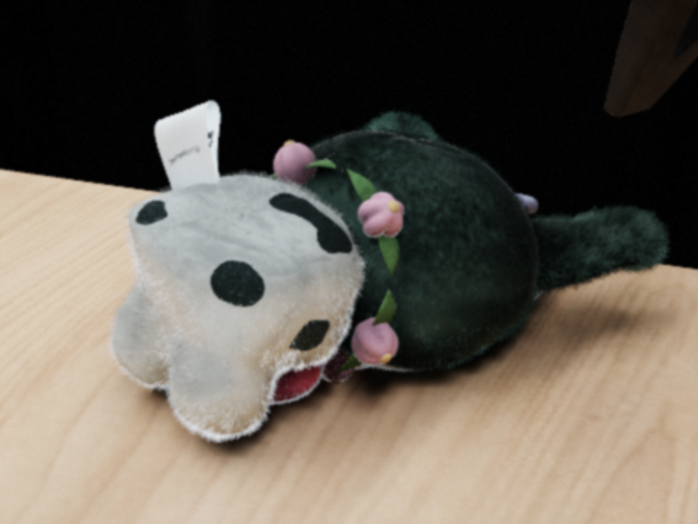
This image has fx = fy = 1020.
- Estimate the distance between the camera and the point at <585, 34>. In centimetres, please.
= 121.9
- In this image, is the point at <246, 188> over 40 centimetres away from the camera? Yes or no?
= No
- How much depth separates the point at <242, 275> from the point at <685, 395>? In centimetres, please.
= 3.3
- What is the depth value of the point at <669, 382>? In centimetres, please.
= 23.4
